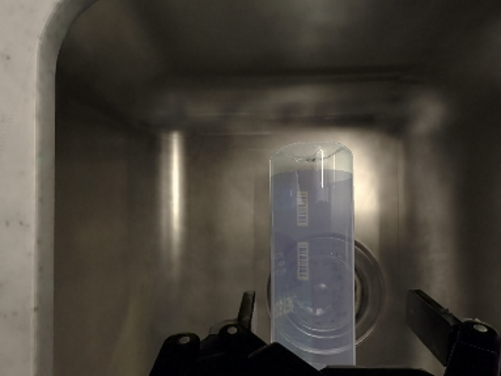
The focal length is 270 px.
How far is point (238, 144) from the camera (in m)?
0.270
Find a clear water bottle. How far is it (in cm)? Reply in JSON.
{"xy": [321, 208], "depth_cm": 19.8}
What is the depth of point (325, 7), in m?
0.160
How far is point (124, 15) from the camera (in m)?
0.162
